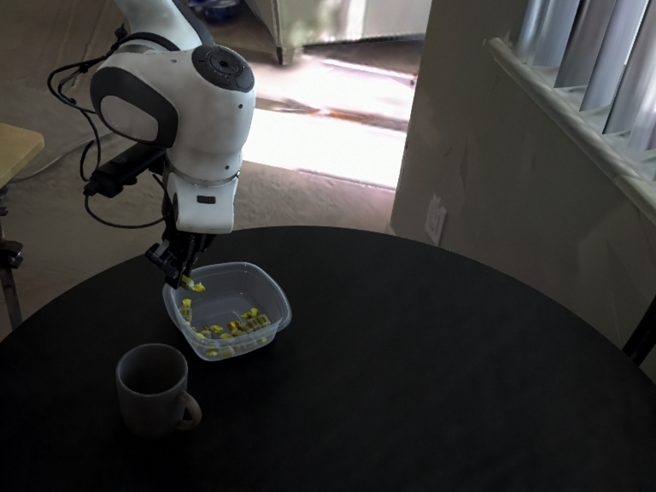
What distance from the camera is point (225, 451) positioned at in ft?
3.667

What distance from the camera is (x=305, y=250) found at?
1.443 metres

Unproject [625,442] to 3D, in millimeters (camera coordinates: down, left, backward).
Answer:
(280, -424, -1202)

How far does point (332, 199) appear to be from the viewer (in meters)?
2.793

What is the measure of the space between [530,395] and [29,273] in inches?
63.74

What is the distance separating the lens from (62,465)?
1075mm

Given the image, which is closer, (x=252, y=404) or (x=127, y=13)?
(x=127, y=13)

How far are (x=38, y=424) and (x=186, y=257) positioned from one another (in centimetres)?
30.4

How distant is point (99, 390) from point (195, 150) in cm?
42.7

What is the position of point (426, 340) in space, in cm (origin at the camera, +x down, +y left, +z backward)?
(14.7, -15.3, -131.3)

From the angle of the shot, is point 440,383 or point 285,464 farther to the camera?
point 440,383

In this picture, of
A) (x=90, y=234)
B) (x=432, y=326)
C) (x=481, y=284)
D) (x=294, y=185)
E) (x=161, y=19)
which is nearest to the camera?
(x=161, y=19)

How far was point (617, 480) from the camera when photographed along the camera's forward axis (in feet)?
3.777

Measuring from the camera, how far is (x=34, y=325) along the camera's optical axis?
1.249m

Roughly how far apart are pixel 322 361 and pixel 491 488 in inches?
11.91

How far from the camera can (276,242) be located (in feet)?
4.764

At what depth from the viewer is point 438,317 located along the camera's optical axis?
1.355 m

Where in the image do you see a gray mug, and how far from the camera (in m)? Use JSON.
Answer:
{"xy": [155, 383], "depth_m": 1.147}
